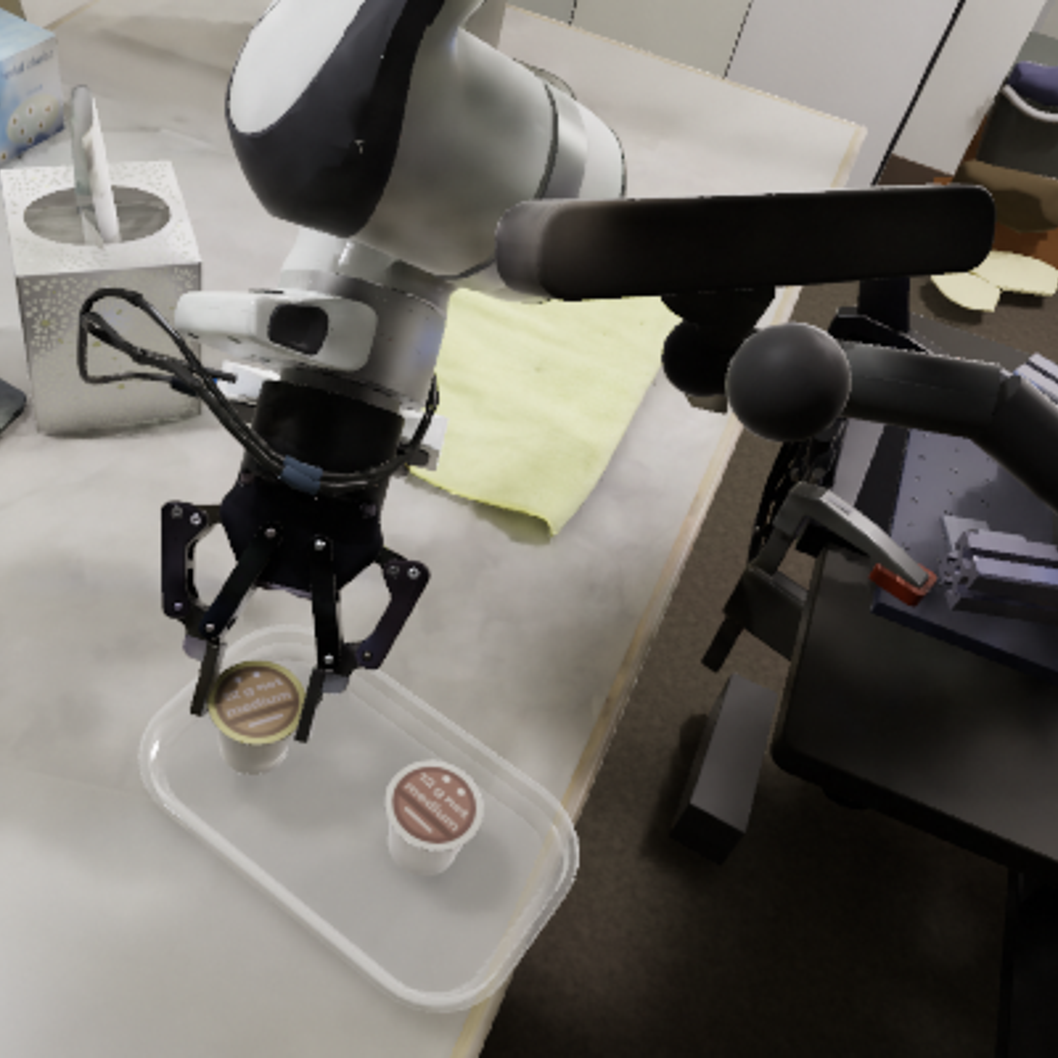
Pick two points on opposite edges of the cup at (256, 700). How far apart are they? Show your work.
Real size ≈ 5.9 cm
Endpoints: (231, 766), (272, 661)
Size in the image = √((272 − 231)² + (766 − 661)²) = 113 px
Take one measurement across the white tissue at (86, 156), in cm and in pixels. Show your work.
Real size ≈ 9.6 cm
Endpoints: (75, 87), (103, 250)
Size in the image = √((103 − 75)² + (250 − 87)²) = 165 px
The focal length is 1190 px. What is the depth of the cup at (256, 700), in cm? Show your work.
Distance = focal length × real size ÷ size in the image = 1190 × 5.9 ÷ 113 = 62.1 cm
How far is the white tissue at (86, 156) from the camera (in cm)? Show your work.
Distance = focal length × real size ÷ size in the image = 1190 × 9.6 ÷ 165 = 69.2 cm
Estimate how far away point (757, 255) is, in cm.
38.1
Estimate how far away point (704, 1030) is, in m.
1.354
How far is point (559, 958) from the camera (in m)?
1.387
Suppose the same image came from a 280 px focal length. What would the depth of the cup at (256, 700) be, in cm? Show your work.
Distance = focal length × real size ÷ size in the image = 280 × 5.9 ÷ 113 = 14.6 cm
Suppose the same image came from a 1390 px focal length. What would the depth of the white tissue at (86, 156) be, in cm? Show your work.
Distance = focal length × real size ÷ size in the image = 1390 × 9.6 ÷ 165 = 80.9 cm
